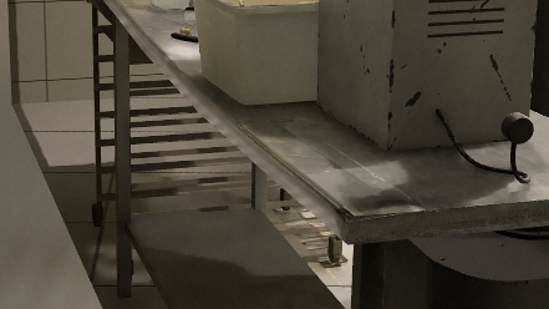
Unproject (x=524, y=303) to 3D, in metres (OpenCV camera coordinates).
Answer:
(0.507, 0.301, 2.678)

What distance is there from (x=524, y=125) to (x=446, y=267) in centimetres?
107.3

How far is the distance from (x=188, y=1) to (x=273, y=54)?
882 mm

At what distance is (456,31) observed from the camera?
1.929 meters

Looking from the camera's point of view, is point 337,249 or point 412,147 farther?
point 337,249

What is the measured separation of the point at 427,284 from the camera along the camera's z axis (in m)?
2.786

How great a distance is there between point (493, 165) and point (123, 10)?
1.326 metres

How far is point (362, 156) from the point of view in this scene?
1921 mm

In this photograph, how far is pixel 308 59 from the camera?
2.216 metres

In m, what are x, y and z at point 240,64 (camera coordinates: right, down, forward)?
(-0.056, -0.149, 2.187)

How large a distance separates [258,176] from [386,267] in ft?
2.067

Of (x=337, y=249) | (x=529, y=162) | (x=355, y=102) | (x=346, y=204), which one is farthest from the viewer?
(x=337, y=249)

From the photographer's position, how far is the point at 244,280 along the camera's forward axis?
3085mm

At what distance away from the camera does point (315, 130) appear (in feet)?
6.778

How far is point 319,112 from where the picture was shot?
2176 millimetres

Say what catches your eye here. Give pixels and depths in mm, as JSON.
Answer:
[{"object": "off-white rectangular tub", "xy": [232, 23], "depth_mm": 2185}]

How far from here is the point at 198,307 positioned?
293.9 cm

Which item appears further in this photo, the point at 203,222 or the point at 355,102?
the point at 203,222
